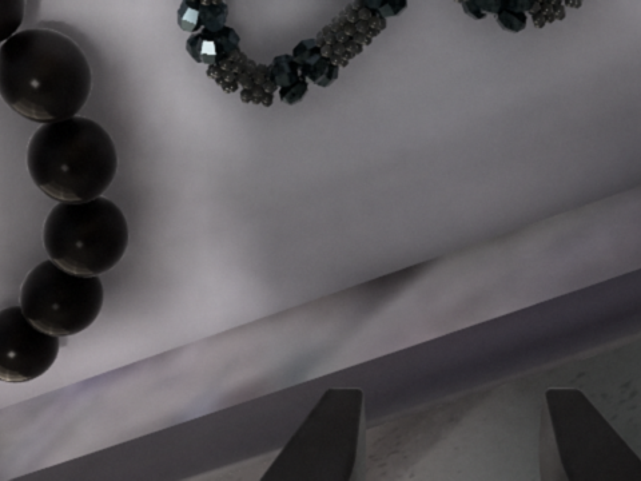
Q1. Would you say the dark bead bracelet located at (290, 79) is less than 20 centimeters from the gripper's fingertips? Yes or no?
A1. Yes

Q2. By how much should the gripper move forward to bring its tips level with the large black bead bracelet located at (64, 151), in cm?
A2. About 6.1 centimeters.

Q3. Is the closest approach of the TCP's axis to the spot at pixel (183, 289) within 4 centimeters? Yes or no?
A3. No

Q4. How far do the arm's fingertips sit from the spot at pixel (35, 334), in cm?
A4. My estimate: 10.9 centimeters.

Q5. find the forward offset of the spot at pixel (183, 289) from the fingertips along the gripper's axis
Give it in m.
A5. Around 0.076 meters forward.

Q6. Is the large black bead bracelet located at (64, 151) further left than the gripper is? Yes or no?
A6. Yes

